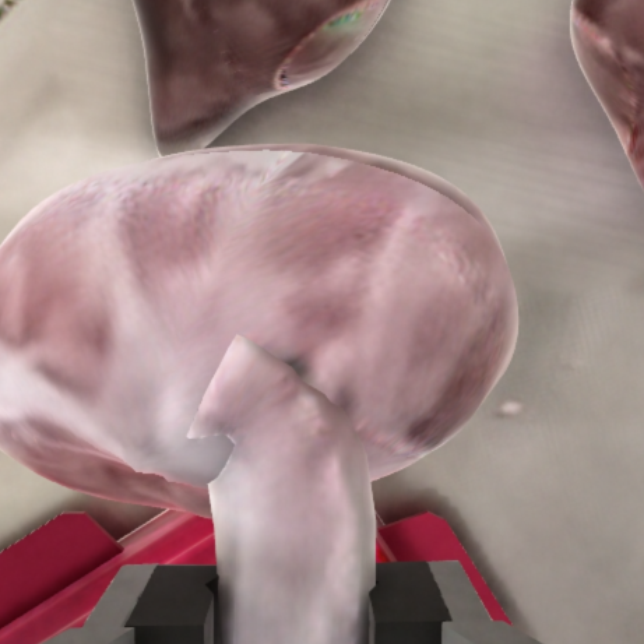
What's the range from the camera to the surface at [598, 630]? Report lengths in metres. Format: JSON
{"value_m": 0.216}
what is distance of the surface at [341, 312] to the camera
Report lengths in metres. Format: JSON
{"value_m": 0.077}
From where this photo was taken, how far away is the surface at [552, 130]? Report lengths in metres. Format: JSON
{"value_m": 0.202}
